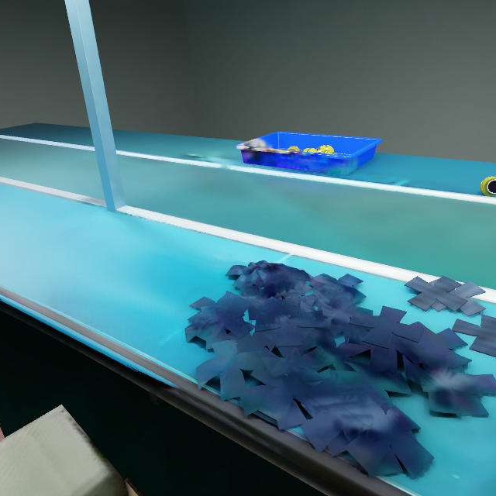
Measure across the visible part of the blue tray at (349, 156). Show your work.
True size ≈ 51.6 cm
Edge pixels: (236, 148), (373, 157)
Size in the image = sqrt((373 - 236)^2 + (157 - 148)^2) = 137 px
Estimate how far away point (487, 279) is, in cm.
78.9
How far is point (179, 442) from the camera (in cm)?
138.8
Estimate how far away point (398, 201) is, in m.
1.187
